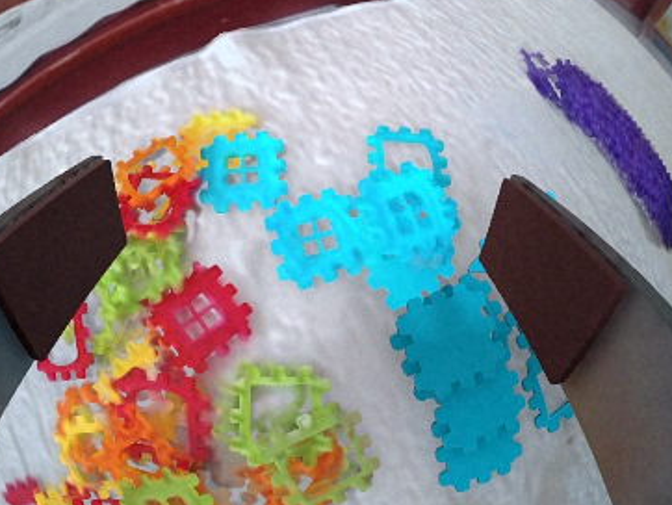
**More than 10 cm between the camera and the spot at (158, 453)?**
yes

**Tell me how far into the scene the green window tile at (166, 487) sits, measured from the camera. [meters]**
0.132

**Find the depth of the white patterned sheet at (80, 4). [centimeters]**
44.3

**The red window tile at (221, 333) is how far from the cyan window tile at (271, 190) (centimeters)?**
8.9

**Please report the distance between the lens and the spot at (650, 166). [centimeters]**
21.4

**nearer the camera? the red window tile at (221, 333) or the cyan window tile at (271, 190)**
red window tile

